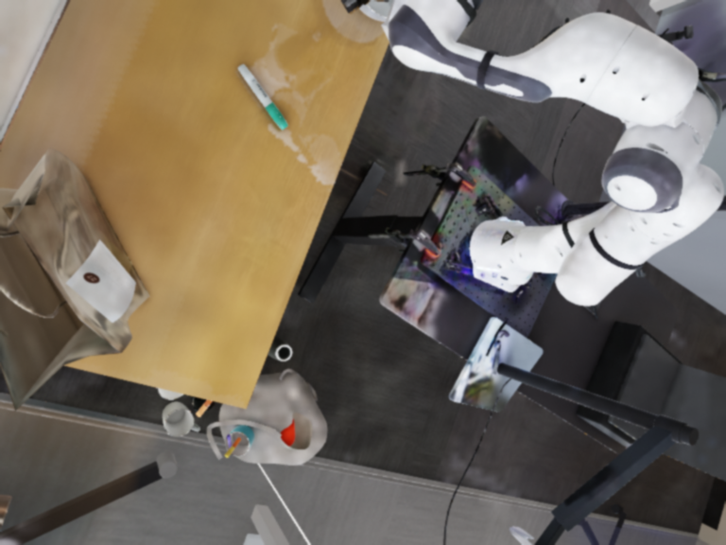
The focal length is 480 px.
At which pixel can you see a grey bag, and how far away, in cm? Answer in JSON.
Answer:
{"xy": [252, 432], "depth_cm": 169.0}

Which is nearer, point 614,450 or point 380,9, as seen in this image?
point 380,9

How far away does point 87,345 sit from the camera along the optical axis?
23.98 inches

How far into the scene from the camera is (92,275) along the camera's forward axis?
2.009 ft

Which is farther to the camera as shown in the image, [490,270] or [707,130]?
[490,270]

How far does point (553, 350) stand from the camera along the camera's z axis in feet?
4.96

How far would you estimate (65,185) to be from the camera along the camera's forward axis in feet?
2.30

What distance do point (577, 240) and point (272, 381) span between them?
118.1 centimetres

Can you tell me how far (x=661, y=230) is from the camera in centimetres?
77.8

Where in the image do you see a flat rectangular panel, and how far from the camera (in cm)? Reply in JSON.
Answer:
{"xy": [481, 392], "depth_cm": 134.8}

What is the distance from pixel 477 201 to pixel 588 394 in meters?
0.55

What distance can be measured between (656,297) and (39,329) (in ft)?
6.13

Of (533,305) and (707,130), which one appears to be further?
(533,305)

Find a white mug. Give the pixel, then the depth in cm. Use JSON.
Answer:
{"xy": [173, 415], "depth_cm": 170.4}

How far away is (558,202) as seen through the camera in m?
1.47

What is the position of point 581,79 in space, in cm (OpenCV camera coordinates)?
(29.8, -26.3, 65.3)

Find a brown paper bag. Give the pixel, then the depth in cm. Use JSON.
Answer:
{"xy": [44, 226], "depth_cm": 58.0}

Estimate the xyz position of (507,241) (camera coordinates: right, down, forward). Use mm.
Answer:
(351, -75, 1170)

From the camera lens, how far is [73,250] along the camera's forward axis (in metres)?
0.64

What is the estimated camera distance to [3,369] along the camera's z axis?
0.52 m

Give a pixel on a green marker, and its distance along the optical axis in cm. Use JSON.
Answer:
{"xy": [259, 93], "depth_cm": 93.1}

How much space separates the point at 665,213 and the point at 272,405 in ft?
4.52
